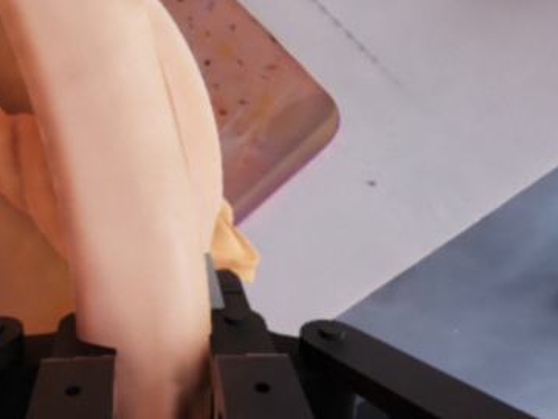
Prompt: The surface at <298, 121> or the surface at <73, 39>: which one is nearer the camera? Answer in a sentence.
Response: The surface at <73, 39> is closest.

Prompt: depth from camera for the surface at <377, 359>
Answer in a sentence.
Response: That's 105 mm.

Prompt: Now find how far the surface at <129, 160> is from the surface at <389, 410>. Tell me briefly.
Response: Around 60 mm.

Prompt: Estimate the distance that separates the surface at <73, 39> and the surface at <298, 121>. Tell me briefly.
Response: approx 366 mm

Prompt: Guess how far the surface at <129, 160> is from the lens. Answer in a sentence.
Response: The camera is 90 mm from the surface at <129, 160>.

